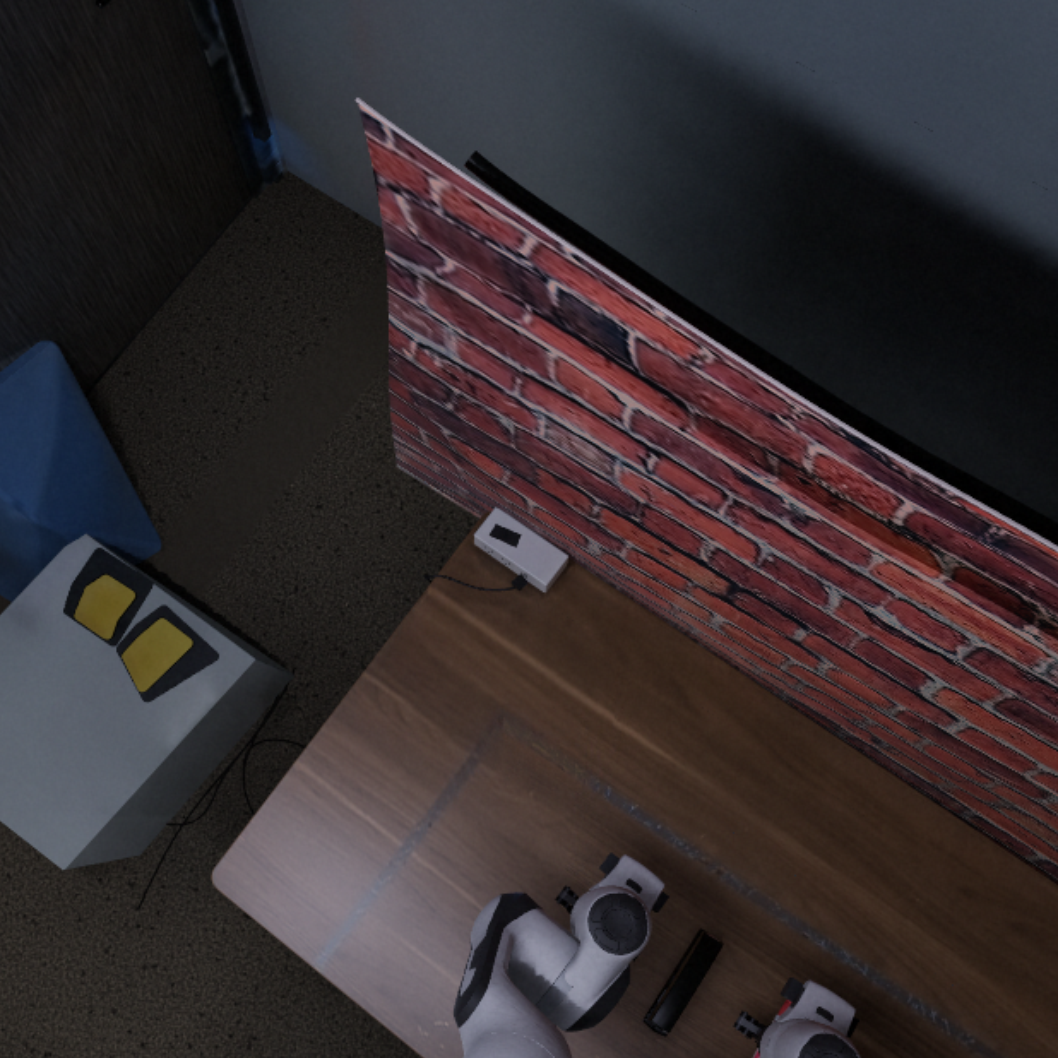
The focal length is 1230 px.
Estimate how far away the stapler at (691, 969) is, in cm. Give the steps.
Real span ≈ 15.5 cm
Endpoints: (653, 1030), (712, 936)
Apparent span = √((712 − 653)² + (1030 − 936)²) = 111 px
Distance = focal length × real span ÷ apparent span = 1230 × 15.5 ÷ 111 = 171.8 cm
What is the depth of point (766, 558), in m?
1.402
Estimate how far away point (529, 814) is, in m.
1.822
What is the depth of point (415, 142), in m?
1.149
